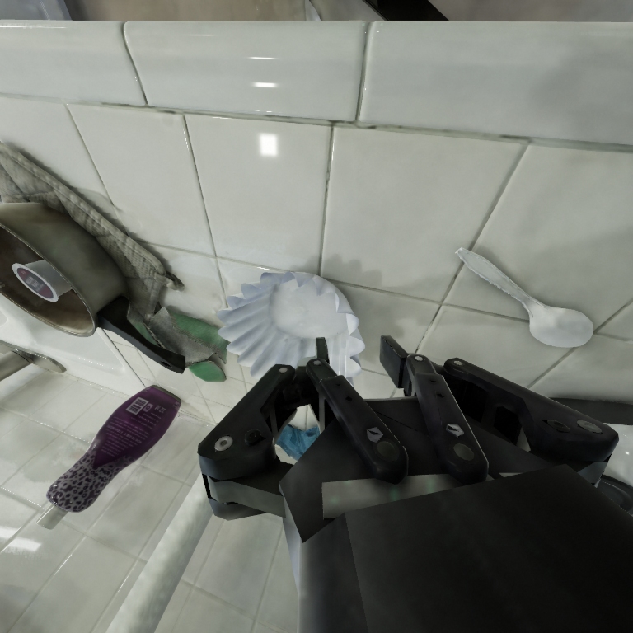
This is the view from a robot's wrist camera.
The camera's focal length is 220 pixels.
**Estimate the distance from the fingertips to the tall white cylinder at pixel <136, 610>. Answer in mm.**
438 mm

**How much should the hand move in the plane normal to the approach direction to point right at the grey pot holder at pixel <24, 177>? Answer in mm.**
Left by 316 mm and up by 141 mm

**How far ahead, along the approach direction, is the grey pot holder from the gripper fingers? Answer in mm.**
109 mm

**To line the hand up with the spot at pixel <303, 194>, how far left or right, and how far up or down? Answer in mm.**
Left by 35 mm and up by 112 mm

**Along the gripper's pointing direction, how far is the fingertip plane from the spot at pixel <270, 75>? Answer in mm.**
17 mm

**Question for the scene: gripper goes 53 mm ahead in its facing direction — is the spot at pixel <326, 196> still beyond it? Answer yes or no.**
No

**For a straight-on approach to the spot at pixel <270, 75>, what lateral and vertical repositioning does the gripper need first? Answer in mm.**
Left by 54 mm and up by 173 mm

**How far ahead of the fingertips, in the direction they point, is the spot at pixel <303, 194>? Answer in mm.**
35 mm

